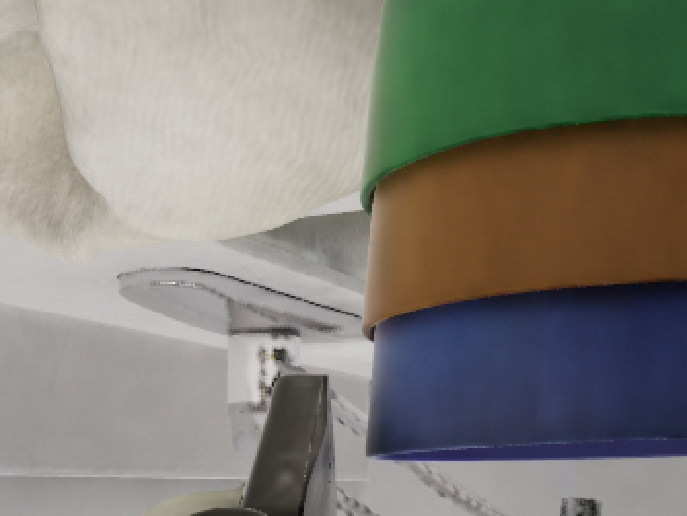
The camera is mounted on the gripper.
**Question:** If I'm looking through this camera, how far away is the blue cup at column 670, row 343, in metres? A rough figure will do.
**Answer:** Around 0.12 m

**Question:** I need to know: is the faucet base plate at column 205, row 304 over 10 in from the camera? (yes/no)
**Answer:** Yes

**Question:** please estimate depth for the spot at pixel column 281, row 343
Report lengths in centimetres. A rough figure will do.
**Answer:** Around 71 cm

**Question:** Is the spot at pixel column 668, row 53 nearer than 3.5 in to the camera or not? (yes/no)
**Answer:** No

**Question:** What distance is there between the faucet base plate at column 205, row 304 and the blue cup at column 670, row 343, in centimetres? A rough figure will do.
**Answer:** Around 54 cm

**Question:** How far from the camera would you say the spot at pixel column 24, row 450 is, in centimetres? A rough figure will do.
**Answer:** Around 74 cm

